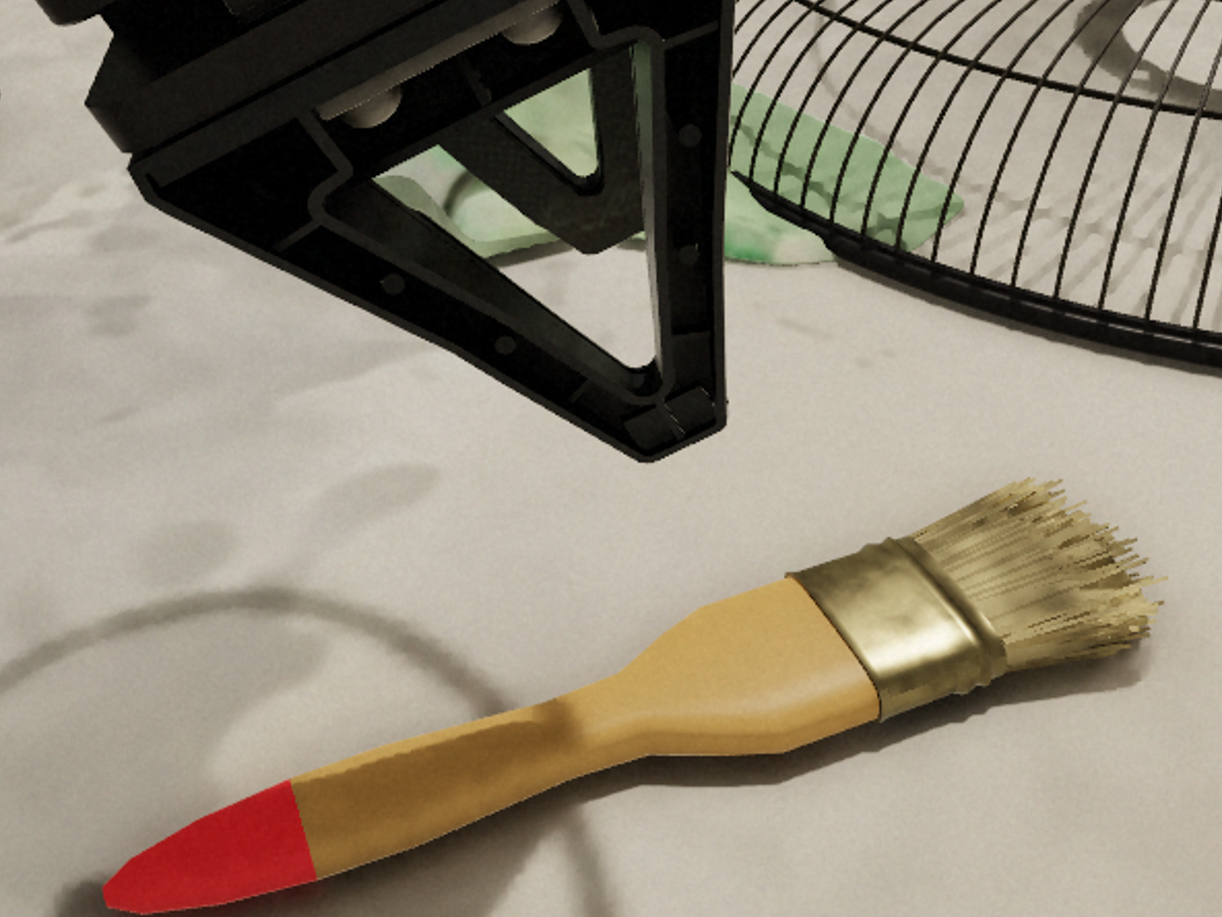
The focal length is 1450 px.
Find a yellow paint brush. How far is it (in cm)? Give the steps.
Location: (940, 641)
Endpoints: (181, 828), (1133, 547)
Apparent span = √((1133 − 181)² + (828 − 547)²) = 993 px
Physical span ≈ 18.7 cm
Distance from the camera = focal length × physical span ÷ apparent span = 1450 × 18.7 ÷ 993 = 27.3 cm
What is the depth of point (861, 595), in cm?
28.7
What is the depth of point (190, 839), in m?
0.244
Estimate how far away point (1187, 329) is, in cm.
37.2
